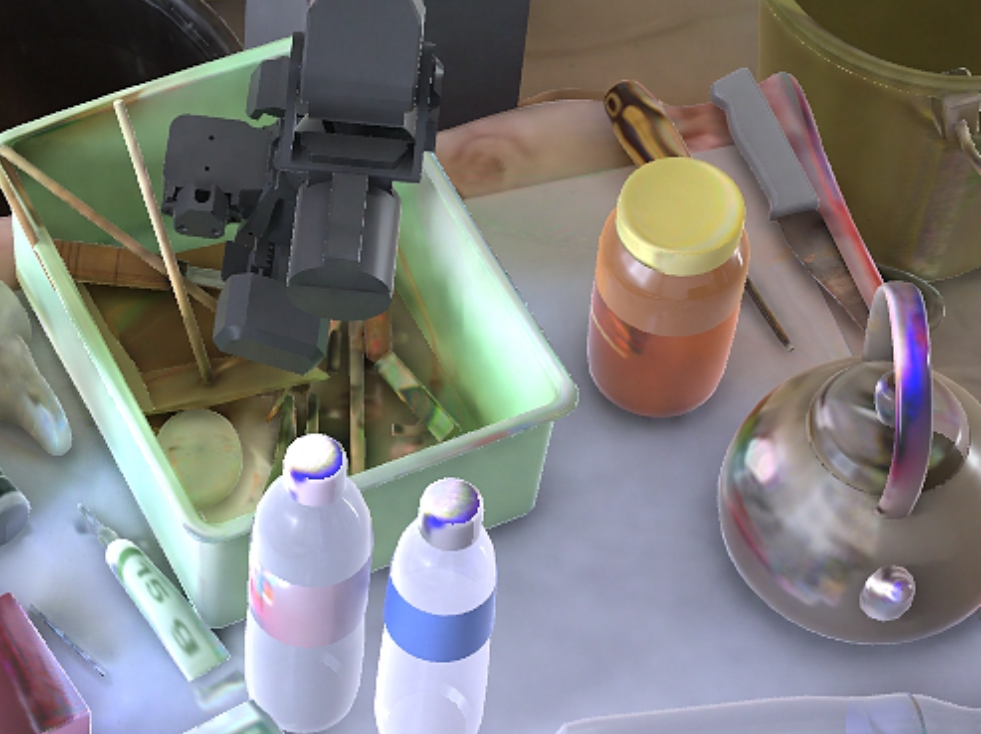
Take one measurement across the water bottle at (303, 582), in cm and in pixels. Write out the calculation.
True size: about 6.3 cm
Opposite edges: (249, 579), (367, 587)
Apparent size = sqrt((367 - 249)^2 + (587 - 579)^2) = 118 px
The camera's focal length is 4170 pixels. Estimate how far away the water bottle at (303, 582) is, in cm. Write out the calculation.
Distance from the camera = focal length * true size / apparent size = 4170 * 6.3 / 118 = 222.6 cm
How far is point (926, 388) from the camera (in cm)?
221.0
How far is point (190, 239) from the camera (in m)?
2.493
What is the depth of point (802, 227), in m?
2.501
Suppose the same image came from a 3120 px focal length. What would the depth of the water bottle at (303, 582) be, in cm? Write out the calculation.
Distance from the camera = focal length * true size / apparent size = 3120 * 6.3 / 118 = 166.6 cm
